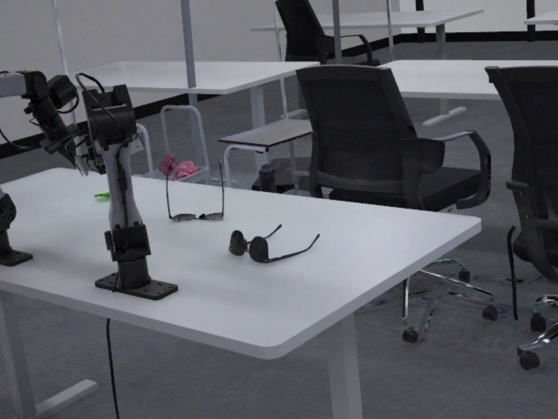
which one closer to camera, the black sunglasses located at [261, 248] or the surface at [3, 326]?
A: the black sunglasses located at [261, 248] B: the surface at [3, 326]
A
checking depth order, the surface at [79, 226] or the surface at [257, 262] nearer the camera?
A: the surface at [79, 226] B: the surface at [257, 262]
B
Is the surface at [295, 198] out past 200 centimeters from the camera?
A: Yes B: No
A
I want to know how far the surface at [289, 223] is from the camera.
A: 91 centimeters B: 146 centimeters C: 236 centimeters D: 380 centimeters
C
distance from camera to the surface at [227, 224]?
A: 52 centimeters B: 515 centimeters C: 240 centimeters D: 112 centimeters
C
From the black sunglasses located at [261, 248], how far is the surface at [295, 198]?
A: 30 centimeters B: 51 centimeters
B
